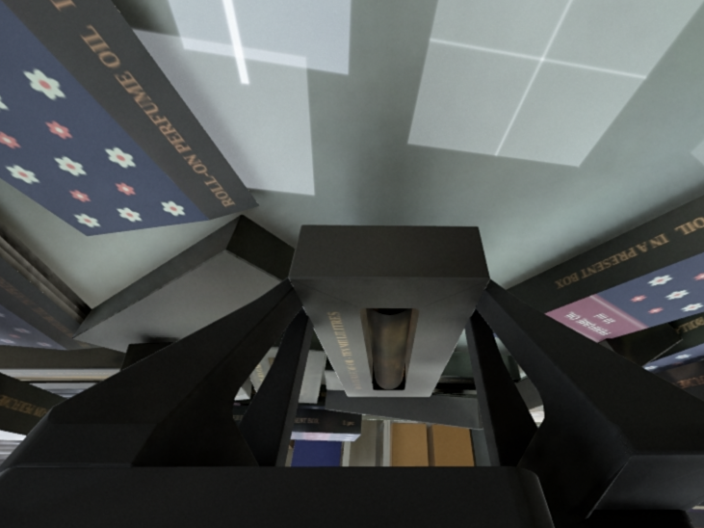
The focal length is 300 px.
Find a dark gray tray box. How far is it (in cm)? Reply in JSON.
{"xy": [391, 267], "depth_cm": 8.9}
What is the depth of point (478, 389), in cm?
10.0
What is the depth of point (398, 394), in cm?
20.6
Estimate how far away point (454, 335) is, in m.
0.121
